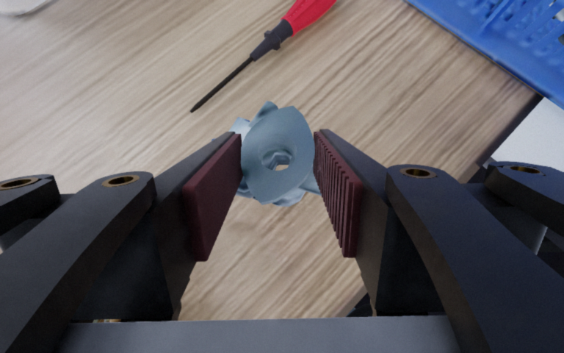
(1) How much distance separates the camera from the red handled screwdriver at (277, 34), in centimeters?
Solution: approximately 23.2 cm
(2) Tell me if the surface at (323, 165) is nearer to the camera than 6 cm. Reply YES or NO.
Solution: NO
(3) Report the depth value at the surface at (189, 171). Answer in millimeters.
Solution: approximately 65 mm
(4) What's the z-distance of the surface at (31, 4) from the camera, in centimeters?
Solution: approximately 27.2 cm
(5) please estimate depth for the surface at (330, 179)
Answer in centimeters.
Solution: approximately 8.1 cm
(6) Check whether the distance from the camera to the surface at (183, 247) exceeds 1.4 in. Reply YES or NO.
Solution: YES
